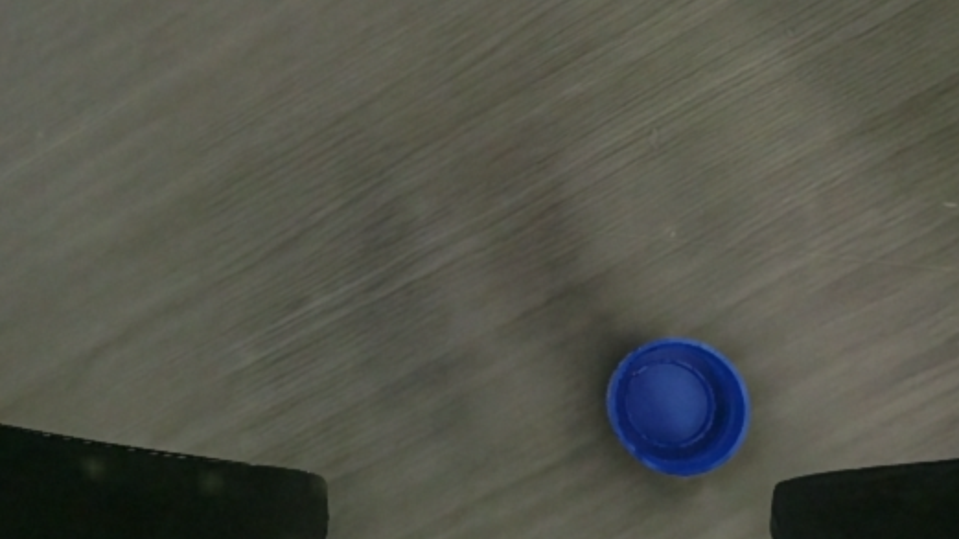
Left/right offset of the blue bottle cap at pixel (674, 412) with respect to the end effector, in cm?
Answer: Right by 3.4 cm.
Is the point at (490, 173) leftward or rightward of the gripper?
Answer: Left.
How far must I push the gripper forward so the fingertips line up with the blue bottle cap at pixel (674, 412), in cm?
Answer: 2.9 cm.
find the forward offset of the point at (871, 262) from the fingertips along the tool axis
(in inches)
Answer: 1.7 in.
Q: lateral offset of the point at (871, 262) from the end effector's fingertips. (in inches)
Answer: Right by 3.4 in.
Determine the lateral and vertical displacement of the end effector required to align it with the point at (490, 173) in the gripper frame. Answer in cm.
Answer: Left by 1.3 cm; up by 5.0 cm.
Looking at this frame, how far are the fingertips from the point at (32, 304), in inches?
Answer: 6.7 in.
